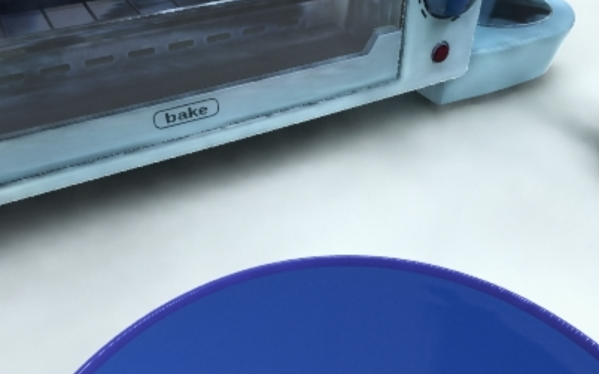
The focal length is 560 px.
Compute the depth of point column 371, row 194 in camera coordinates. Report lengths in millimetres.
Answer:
Somewhere near 303 millimetres.
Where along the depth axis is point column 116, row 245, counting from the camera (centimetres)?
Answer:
It's 27.0 centimetres away.
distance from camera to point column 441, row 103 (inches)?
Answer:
Somewhere near 14.6 inches.
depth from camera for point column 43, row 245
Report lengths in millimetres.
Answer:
Somewhere near 271 millimetres.
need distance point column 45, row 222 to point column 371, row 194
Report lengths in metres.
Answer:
About 0.168 metres, straight-line.
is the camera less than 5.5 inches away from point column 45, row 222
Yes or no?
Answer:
No
